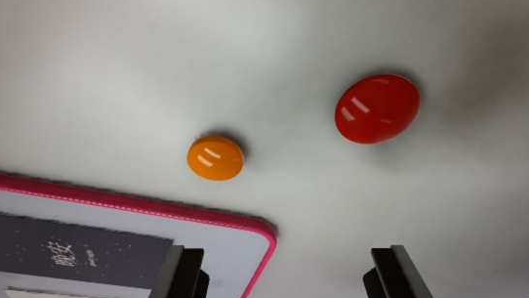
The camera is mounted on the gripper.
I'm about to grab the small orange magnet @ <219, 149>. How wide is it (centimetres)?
Roughly 3.0 cm
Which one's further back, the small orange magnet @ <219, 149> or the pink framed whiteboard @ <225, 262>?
The pink framed whiteboard
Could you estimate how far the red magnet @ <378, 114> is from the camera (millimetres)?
Roughly 113 mm
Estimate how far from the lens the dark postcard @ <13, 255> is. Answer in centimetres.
Roughly 19.5 cm
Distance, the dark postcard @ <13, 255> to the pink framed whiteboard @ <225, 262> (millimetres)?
Roughly 164 mm
